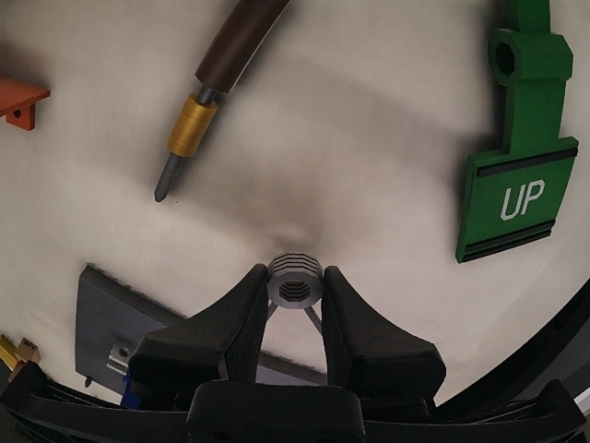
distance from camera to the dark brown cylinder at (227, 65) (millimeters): 83
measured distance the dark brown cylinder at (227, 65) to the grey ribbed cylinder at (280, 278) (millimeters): 78
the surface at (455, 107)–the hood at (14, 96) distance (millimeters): 190
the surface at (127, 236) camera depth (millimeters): 141
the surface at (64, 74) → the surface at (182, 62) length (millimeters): 62
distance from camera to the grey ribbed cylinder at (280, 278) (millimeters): 111
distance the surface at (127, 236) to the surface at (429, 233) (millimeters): 157
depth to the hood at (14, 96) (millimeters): 78
